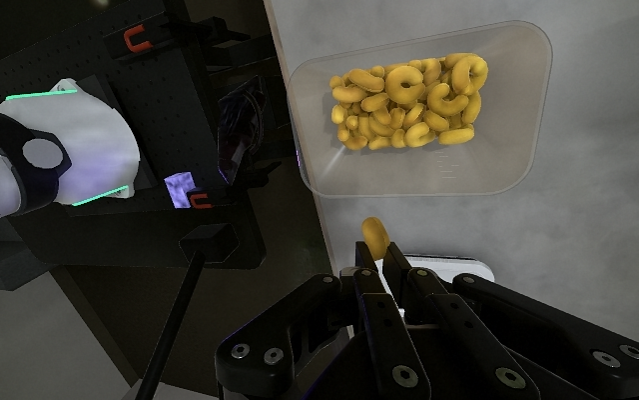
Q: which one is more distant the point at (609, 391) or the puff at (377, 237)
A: puff at (377, 237)
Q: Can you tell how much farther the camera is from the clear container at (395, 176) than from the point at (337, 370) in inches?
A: 5.9
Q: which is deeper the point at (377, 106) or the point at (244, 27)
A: point at (244, 27)
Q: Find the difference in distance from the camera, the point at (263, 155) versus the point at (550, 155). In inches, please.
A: 33.4
